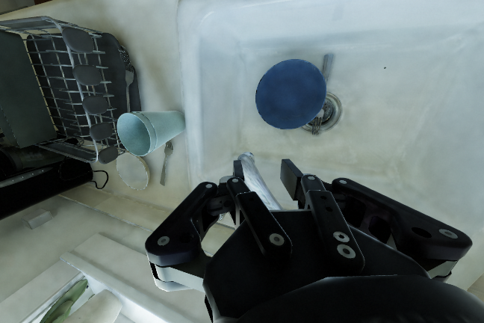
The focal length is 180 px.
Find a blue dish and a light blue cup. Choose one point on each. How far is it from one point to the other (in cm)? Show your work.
Blue dish: pixel (285, 101), depth: about 49.8 cm
Light blue cup: pixel (143, 138), depth: about 40.8 cm
Gap in the image plane: about 38.2 cm
Depth gap = 49.8 - 40.8 = 9.0 cm
Distance = sqrt(gap in the image plane^2 + depth gap^2) = sqrt(38.2^2 + 9.0^2) = 39.2 cm
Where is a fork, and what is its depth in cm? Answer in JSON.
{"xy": [128, 75], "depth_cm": 44.8}
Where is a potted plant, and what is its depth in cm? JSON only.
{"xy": [102, 303], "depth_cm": 36.7}
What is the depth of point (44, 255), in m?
0.491
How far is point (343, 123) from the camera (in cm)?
48.6
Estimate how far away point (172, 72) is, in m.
0.423
